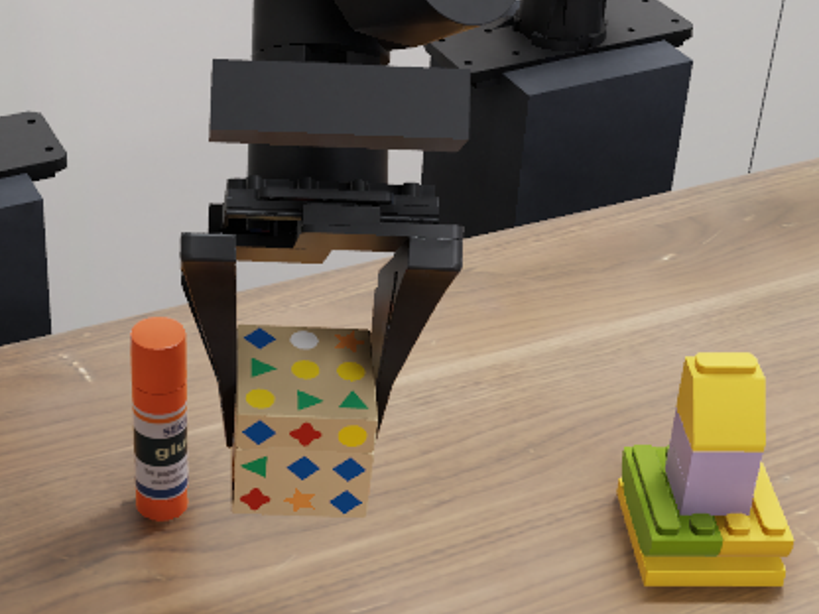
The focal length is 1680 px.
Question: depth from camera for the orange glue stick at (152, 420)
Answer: 78.3 cm

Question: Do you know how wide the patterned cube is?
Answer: 5.7 cm

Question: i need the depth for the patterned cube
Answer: 68.4 cm

